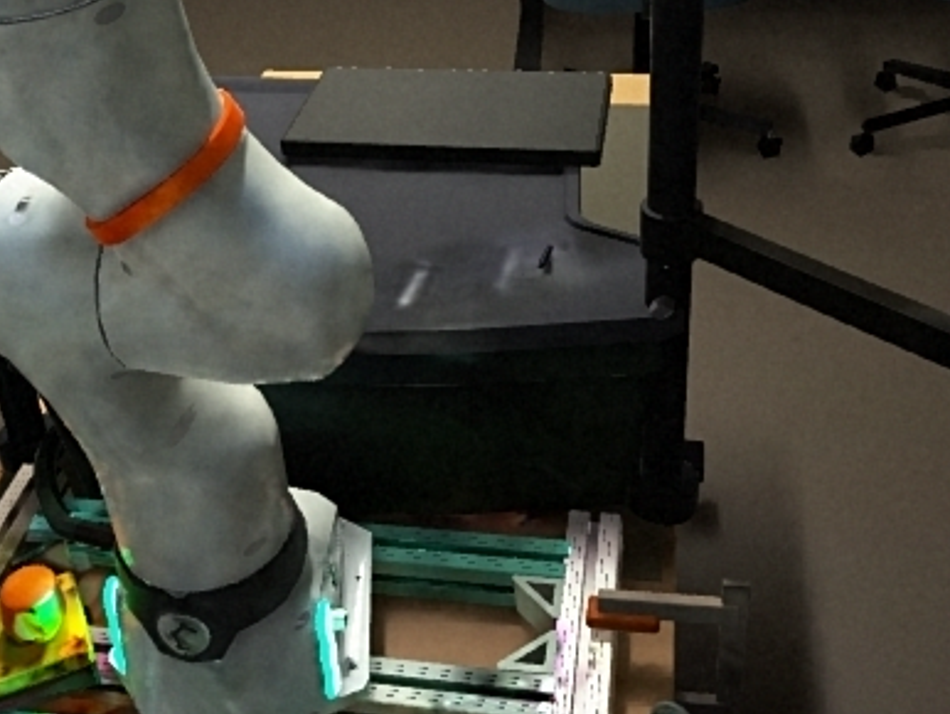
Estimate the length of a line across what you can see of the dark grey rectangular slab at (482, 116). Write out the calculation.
Real size ≈ 29.7 cm
Edges: (295, 113), (607, 119)
Size in the image = √((607 − 295)² + (119 − 113)²) = 312 px
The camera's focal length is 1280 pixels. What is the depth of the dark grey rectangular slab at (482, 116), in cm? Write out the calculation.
Distance from the camera = focal length × real size ÷ size in the image = 1280 × 29.7 ÷ 312 = 121.8 cm
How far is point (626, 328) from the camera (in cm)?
93.2
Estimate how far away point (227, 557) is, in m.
0.758
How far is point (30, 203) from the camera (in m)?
0.686
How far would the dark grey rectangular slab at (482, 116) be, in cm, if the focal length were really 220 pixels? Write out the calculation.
Distance from the camera = focal length × real size ÷ size in the image = 220 × 29.7 ÷ 312 = 20.9 cm
